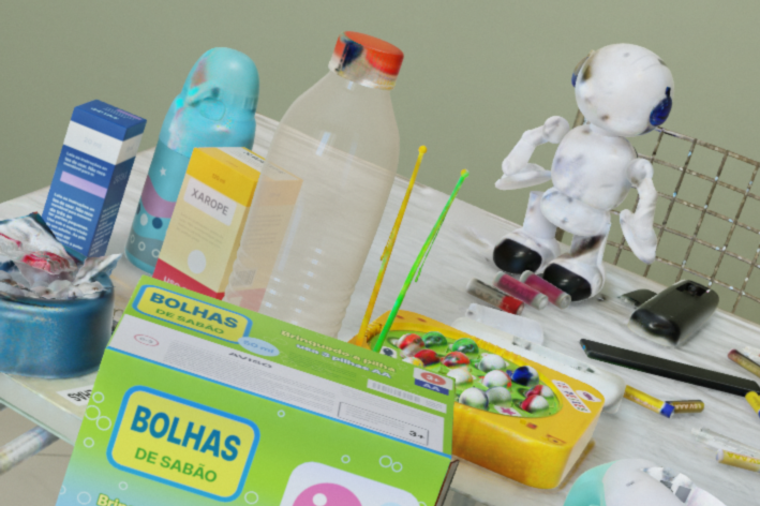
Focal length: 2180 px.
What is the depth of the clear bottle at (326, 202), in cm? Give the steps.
Real size ≈ 8.2 cm
Endpoints: (258, 179), (380, 220)
Apparent size = √((380 − 258)² + (220 − 179)²) = 129 px
Distance = focal length × real size ÷ apparent size = 2180 × 8.2 ÷ 129 = 138.6 cm
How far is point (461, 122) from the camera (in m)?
3.580
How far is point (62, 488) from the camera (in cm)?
112.4
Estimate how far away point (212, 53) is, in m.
1.534
